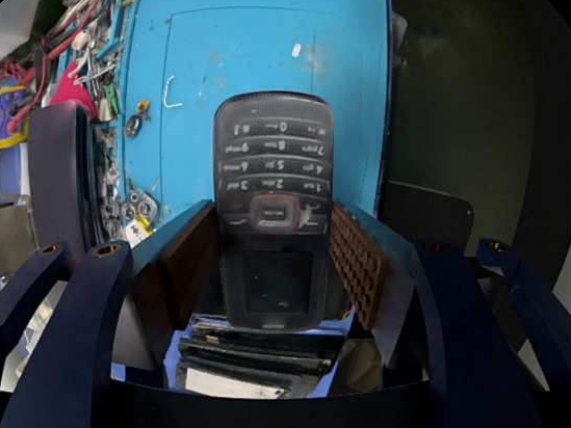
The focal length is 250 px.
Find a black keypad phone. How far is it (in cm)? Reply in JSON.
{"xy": [271, 178], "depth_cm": 8.6}
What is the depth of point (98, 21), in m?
0.119
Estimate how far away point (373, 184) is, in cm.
18.7
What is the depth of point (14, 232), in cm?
15.9
